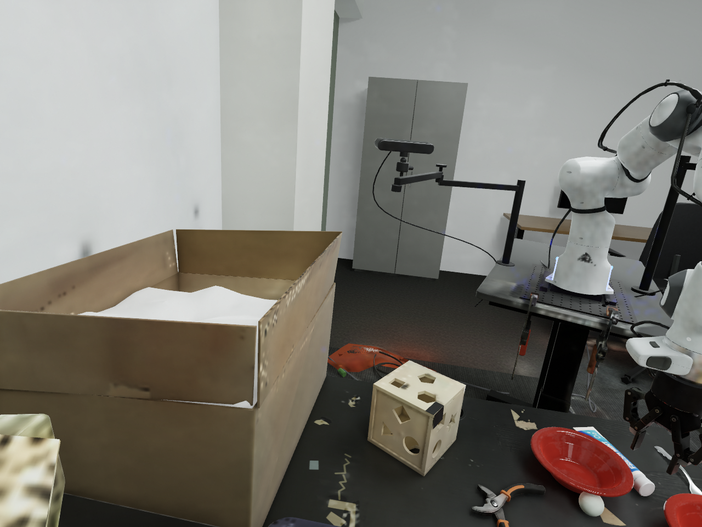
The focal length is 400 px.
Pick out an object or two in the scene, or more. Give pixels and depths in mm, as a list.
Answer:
- orange handled pliers (491, 504): 717 mm
- red bowl (555, 449): 858 mm
- white ball (596, 509): 708 mm
- wooden shape sorter cube (410, 396): 790 mm

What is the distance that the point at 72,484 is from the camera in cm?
60.3

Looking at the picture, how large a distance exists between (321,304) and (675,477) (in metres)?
0.814

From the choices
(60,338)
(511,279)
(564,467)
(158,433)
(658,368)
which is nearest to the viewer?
(60,338)

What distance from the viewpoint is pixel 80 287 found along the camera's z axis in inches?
29.32

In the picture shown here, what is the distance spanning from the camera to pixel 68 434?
1.873 ft

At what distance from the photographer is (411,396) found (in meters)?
0.791

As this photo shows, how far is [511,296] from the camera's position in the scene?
1.211 metres

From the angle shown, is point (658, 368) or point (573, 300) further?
point (573, 300)

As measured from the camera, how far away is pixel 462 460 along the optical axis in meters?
0.829

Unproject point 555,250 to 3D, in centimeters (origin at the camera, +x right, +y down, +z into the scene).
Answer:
(94.0, -6.2, 185.7)

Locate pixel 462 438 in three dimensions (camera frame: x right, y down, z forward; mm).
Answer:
(247, 387, 892)

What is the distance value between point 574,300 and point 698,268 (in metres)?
0.632

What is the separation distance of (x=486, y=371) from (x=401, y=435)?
6.405 ft

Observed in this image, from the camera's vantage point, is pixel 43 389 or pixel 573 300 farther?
pixel 573 300

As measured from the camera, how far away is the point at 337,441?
853mm

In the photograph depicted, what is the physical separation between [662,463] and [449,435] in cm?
47.1

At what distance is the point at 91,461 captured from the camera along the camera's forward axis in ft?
1.912
